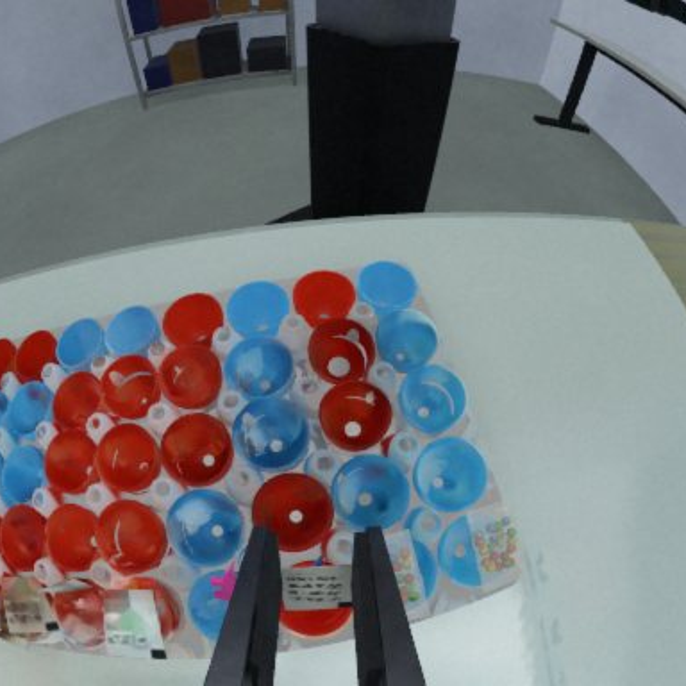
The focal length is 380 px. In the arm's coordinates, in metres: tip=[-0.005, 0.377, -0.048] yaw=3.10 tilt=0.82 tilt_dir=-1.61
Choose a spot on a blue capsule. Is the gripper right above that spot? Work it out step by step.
Blue capsule: pixel (245, 354)
Going straight down, the gripper lands at: (318, 555)
Offset right in the image: about -0.033 m
Offset up in the image: about 0.087 m
Image right, in the arm's axes = (cos(yaw), sin(yaw)) = (cos(3.10), sin(3.10)) = (-0.999, 0.042)
Image up, in the arm's axes = (-sin(yaw), cos(yaw)) = (-0.042, -0.999)
Move = offset right * image right + offset up * image up = -0.033 * (-0.999, 0.042) + 0.087 * (-0.042, -0.999) = (0.029, -0.088) m
Goal = tip + move = (-0.005, 0.377) + (0.029, -0.088) = (0.024, 0.289) m
Distance to move = sqrt(0.029^2 + (-0.088)^2) = 0.093 m
Lined up (within 0.02 m)? 0.093 >= 0.02, so no
